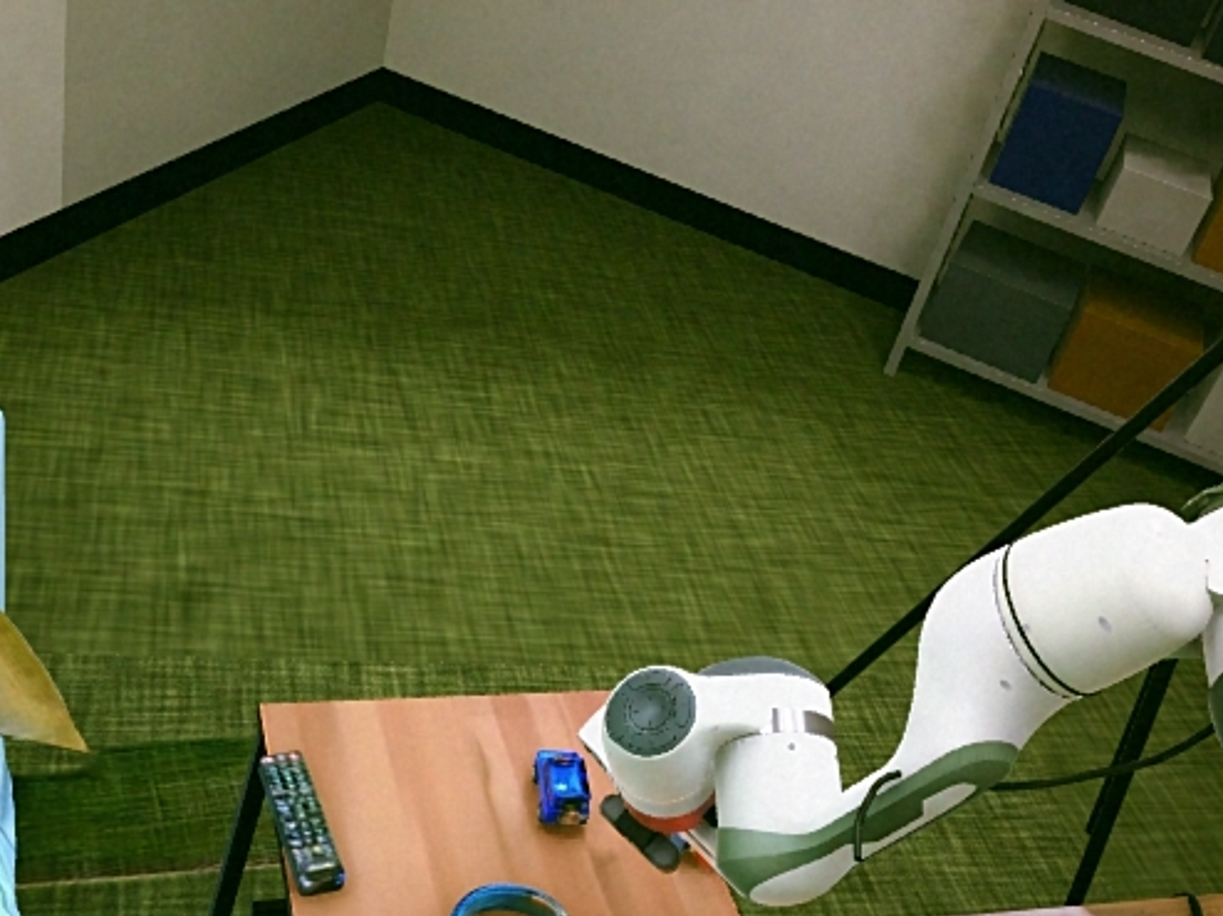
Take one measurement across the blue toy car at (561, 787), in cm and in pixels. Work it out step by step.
True size ~ 8.1 cm
Endpoints: (561, 750), (561, 826)
Size in pixels = 826 - 750 = 76 px
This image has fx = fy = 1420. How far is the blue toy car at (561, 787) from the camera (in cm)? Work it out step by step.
Depth = focal length * true size / size in pixels = 1420 * 8.1 / 76 = 151.3 cm
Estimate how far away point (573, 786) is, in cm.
147.4
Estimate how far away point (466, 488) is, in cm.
273.5
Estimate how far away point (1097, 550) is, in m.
0.863
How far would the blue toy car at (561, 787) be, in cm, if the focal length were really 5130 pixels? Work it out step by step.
Depth = focal length * true size / size in pixels = 5130 * 8.1 / 76 = 546.8 cm
